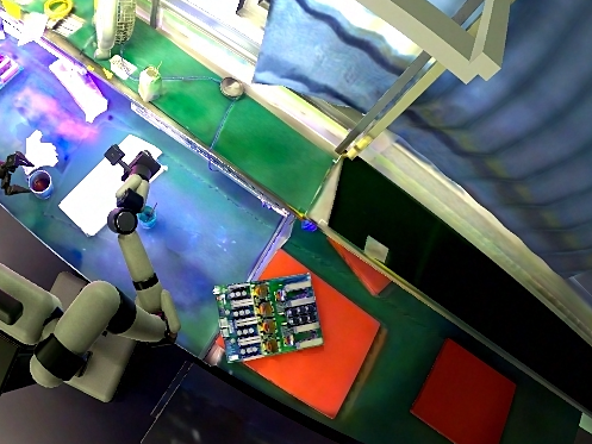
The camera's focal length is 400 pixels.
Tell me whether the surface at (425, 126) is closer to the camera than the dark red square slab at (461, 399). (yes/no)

Yes.

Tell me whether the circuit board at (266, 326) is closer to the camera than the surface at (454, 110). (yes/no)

No.

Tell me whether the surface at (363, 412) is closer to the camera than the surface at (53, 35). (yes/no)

No.

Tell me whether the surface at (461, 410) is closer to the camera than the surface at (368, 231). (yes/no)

No.

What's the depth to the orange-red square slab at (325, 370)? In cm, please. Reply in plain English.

From the viewpoint of this photo, the orange-red square slab at (325, 370) is 135 cm away.

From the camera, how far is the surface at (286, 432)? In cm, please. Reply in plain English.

The z-distance from the camera to the surface at (286, 432) is 153 cm.

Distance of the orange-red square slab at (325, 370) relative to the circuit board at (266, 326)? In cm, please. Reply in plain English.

The distance from the circuit board at (266, 326) to the orange-red square slab at (325, 370) is 28 cm.

